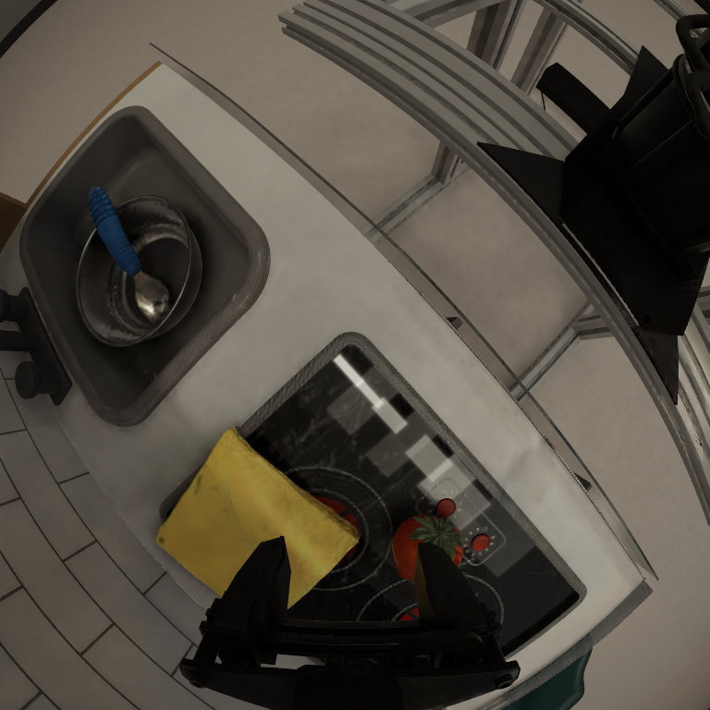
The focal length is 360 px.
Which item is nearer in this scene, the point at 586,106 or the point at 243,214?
the point at 243,214

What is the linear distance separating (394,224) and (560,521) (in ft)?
2.083

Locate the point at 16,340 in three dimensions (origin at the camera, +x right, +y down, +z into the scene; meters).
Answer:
(-0.261, -0.011, 0.186)

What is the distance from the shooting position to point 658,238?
0.127 meters

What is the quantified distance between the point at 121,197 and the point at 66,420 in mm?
216

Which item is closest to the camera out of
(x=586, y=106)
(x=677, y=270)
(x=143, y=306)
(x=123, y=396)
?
(x=677, y=270)

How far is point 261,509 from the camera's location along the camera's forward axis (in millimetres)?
198

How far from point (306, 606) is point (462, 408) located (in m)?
0.171

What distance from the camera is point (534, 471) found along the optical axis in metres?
0.199

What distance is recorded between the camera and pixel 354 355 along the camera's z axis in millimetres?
202

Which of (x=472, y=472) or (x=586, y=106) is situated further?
(x=586, y=106)

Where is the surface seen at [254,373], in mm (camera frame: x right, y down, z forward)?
(-61, 11, 209)

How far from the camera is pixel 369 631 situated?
0.092m

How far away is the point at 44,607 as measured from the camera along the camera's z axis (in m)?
0.105

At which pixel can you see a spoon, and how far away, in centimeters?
(155, 297), 26.0 centimeters

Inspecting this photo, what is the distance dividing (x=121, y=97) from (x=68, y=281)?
0.184 m

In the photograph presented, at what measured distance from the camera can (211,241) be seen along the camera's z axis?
0.268m

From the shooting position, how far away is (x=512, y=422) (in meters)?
0.201
